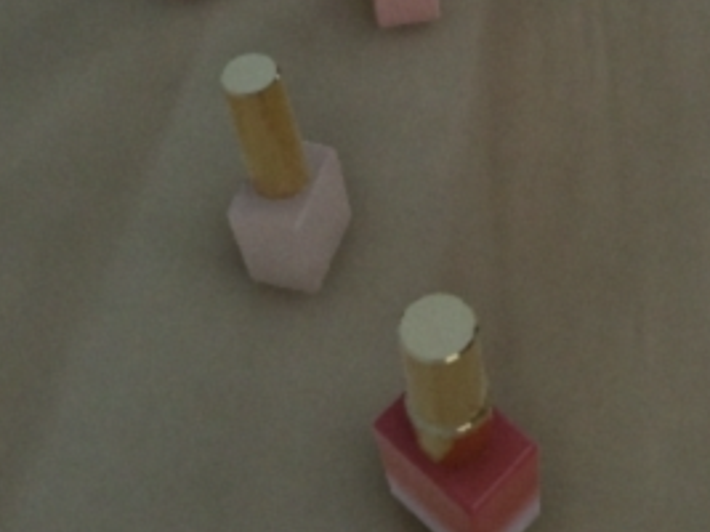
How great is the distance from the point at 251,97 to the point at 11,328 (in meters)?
0.109

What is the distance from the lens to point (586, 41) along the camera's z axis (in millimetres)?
356

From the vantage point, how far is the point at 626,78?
1.130ft

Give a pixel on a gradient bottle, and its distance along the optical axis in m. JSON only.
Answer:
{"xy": [456, 517], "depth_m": 0.242}

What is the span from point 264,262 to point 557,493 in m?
0.101

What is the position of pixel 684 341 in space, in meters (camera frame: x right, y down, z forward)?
(0.089, 0.021, 0.289)

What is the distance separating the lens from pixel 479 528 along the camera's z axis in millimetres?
240

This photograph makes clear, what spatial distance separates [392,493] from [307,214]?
74 millimetres

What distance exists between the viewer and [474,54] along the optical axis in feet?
1.180

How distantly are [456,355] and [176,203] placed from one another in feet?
0.527

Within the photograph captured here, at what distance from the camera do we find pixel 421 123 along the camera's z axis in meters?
0.346

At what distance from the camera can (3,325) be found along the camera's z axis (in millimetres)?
325

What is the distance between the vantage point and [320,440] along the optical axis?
290 millimetres

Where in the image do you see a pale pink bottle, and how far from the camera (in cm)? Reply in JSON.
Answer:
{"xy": [309, 227], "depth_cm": 29.6}

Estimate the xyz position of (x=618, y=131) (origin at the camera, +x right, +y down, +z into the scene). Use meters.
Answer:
(0.082, -0.042, 0.333)

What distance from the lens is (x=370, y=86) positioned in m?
0.358
